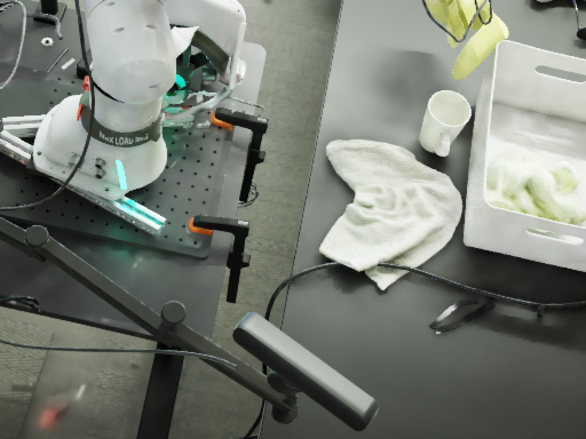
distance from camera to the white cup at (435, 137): 6 feet
